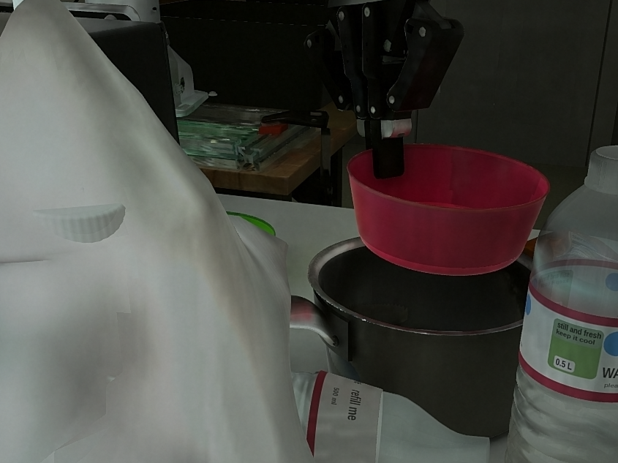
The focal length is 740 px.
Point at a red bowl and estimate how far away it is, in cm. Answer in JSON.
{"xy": [442, 191], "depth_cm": 49.7}
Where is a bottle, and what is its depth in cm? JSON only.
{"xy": [611, 231], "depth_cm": 28.3}
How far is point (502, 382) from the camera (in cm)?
42.9
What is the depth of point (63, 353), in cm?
20.8
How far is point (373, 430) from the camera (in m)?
0.373
